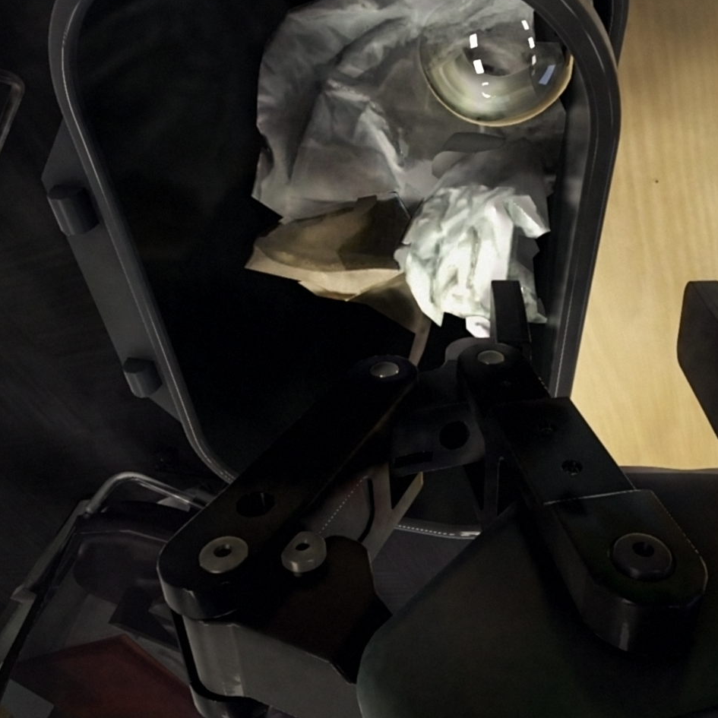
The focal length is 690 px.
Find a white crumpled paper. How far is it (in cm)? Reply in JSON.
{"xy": [488, 214], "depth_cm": 20.1}
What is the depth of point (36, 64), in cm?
135.2
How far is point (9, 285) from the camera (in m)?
1.79
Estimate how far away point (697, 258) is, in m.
0.48
